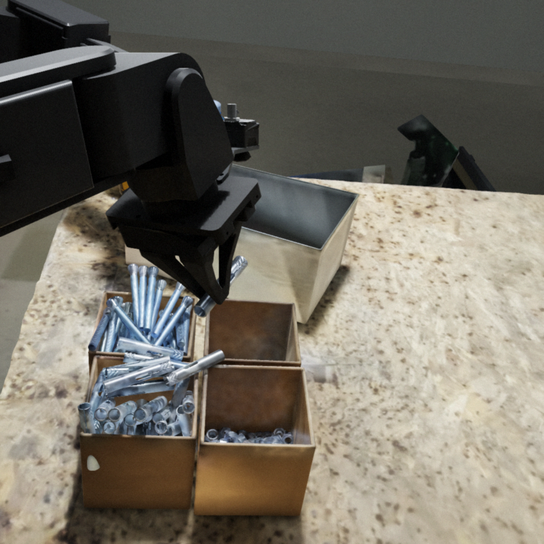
Between the brown nut box at (271, 489) and the brown sleeve box at (145, 482), the distance is 12.7 centimeters.
In this image, the depth of the threaded bolt at (186, 304) is roughly 81.5 centimeters.
Looking through the camera, the brown nut box at (271, 489) is about 71.8 centimeters away.
The actual distance between the threaded bolt at (186, 304) and the silver sleeve at (202, 310) is close to 24.5 centimeters.
In this photo, of the silver sleeve at (202, 310) and the spot at pixel (119, 493), the more distant one is the spot at pixel (119, 493).
